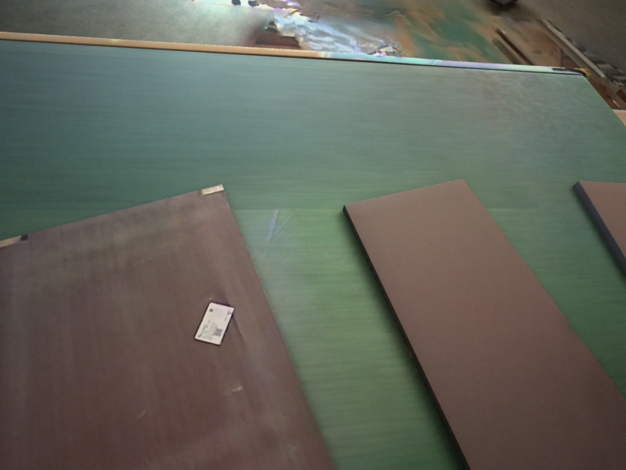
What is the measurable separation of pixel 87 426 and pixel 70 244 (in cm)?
29.9

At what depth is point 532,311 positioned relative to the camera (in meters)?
0.589

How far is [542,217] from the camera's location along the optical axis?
0.743 meters

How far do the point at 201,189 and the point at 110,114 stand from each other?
1.056ft

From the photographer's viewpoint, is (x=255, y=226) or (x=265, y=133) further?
(x=265, y=133)

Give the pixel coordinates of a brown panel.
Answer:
[519,352]

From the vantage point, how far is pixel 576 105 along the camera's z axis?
1009 mm

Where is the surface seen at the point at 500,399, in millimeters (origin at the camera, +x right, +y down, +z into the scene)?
(290, 254, 503)

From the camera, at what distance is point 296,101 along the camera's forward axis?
87.0cm

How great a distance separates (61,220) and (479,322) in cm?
78.2

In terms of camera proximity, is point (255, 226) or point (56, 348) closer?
point (56, 348)

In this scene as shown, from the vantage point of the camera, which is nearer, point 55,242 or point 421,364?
point 421,364

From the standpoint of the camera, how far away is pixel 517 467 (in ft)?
1.499

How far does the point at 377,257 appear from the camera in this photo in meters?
0.614

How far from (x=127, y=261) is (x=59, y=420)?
237 millimetres

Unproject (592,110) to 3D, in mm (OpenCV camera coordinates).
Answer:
(860, -382, 1001)

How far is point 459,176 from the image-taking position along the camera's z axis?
0.785 m

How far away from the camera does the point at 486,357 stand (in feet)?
1.755
